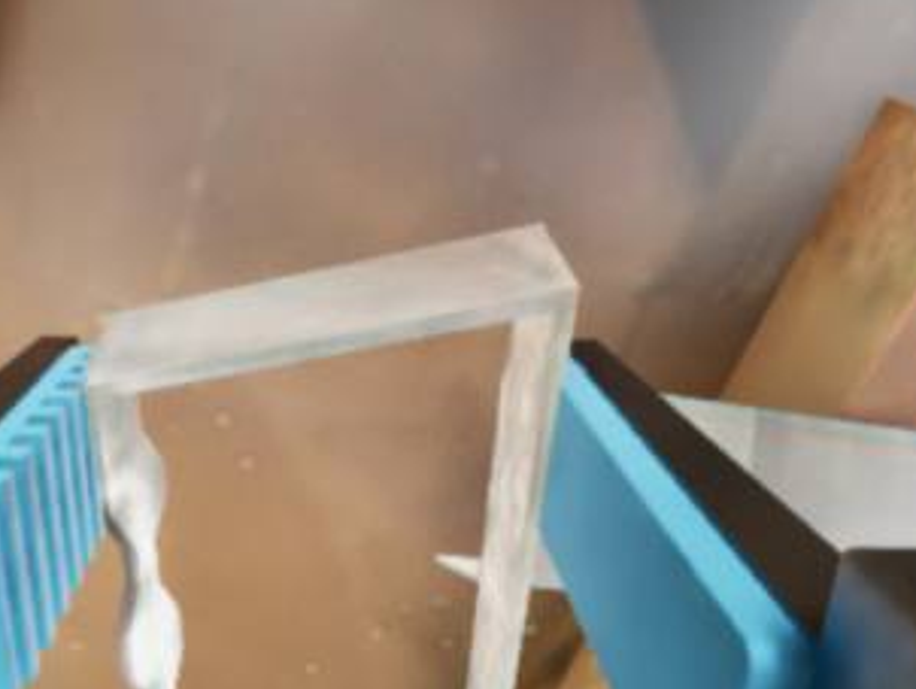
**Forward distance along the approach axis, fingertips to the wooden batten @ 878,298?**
0.073 m

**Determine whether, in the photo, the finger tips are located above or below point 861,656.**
above

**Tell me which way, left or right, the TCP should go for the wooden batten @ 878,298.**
right

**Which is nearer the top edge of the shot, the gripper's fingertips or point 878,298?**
point 878,298

